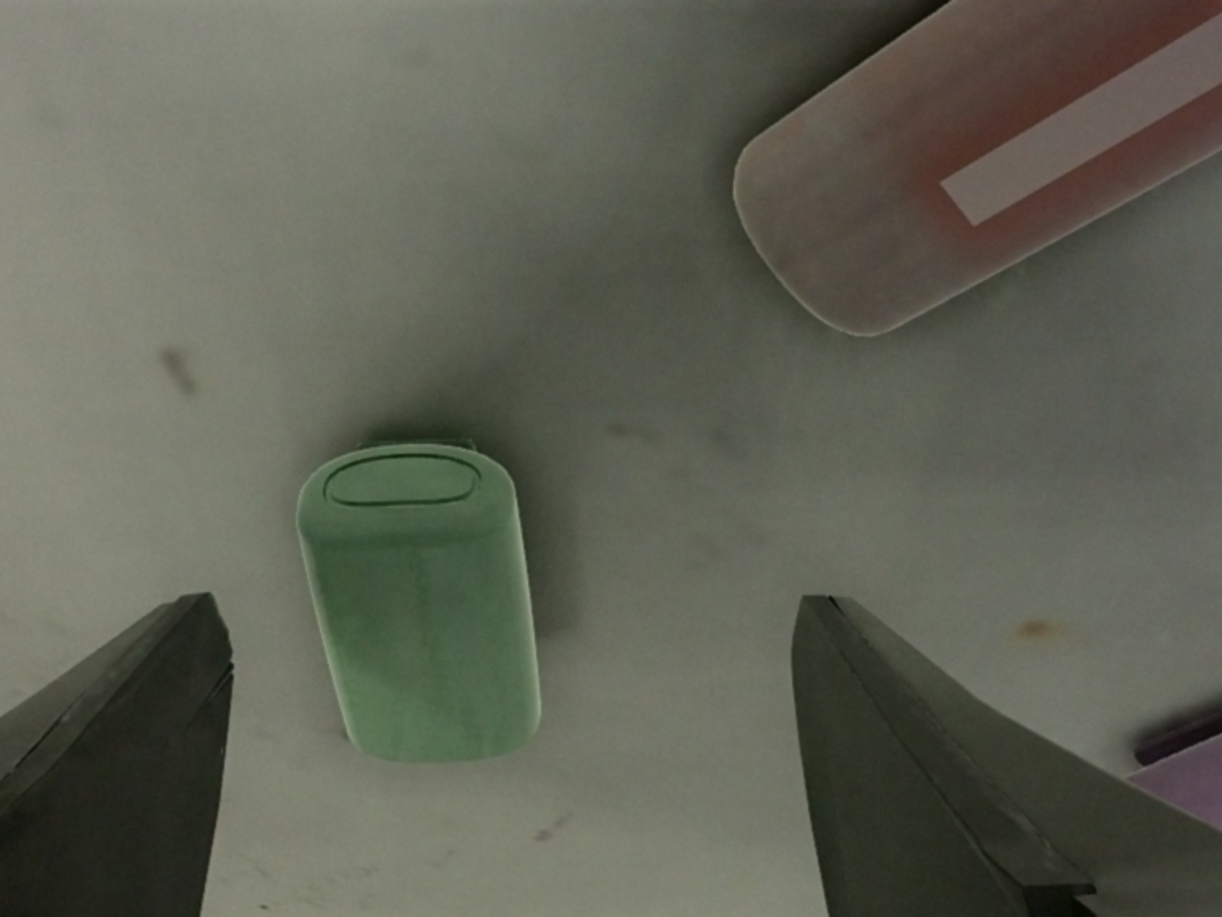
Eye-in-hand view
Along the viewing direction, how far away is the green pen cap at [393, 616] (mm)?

Roughly 161 mm from the viewpoint.

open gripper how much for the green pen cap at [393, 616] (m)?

My estimate is 0.023 m.

